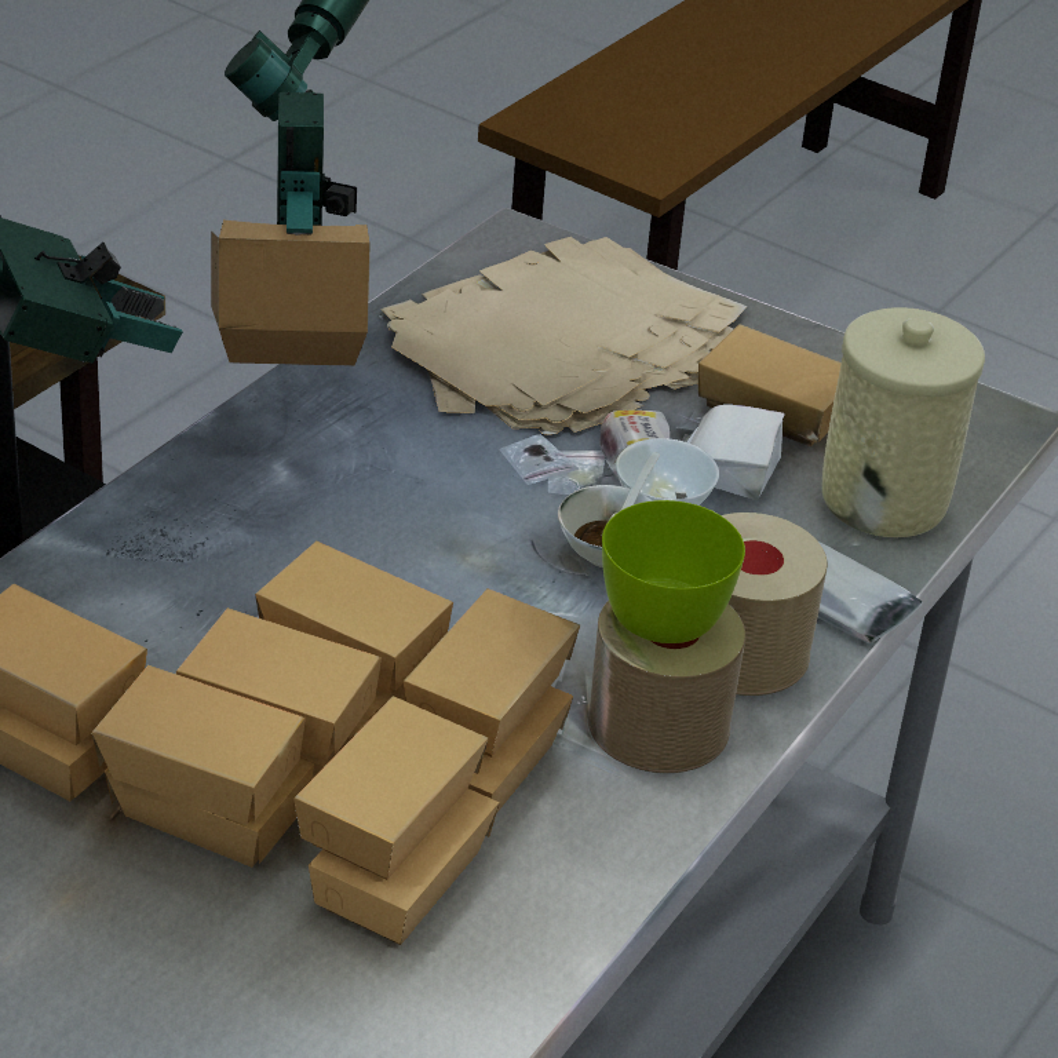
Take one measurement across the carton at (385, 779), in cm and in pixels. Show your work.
Actual size ≈ 9.7 cm
Edge pixels: (345, 744), (436, 824)
Size in the image = √((436 − 345)² + (824 − 744)²) = 121 px
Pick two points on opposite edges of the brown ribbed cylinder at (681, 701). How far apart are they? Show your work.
Actual size ≈ 12.2 cm
Edge pixels: (592, 687), (732, 710)
Size in the image = √((732 − 592)² + (710 − 687)²) = 142 px
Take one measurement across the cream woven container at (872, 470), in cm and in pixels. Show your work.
Actual size ≈ 13.0 cm
Edge pixels: (826, 440), (959, 463)
Size in the image = √((959 − 826)² + (463 − 440)²) = 135 px
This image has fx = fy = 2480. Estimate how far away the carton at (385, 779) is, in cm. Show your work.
Distance = focal length × actual size / size in the image = 2480 × 9.7 / 121 = 198.8 cm
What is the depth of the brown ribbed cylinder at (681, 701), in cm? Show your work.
Distance = focal length × actual size / size in the image = 2480 × 12.2 / 142 = 213.1 cm
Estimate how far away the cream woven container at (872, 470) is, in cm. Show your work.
Distance = focal length × actual size / size in the image = 2480 × 13.0 / 135 = 238.8 cm
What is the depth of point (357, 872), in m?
1.950
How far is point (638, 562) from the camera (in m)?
2.161
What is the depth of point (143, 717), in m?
1.993
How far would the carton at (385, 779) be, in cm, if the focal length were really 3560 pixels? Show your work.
Distance = focal length × actual size / size in the image = 3560 × 9.7 / 121 = 285.4 cm
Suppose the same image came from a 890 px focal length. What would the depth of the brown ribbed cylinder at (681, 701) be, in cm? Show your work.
Distance = focal length × actual size / size in the image = 890 × 12.2 / 142 = 76.5 cm
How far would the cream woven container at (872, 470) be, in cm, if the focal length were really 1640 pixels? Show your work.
Distance = focal length × actual size / size in the image = 1640 × 13.0 / 135 = 157.9 cm
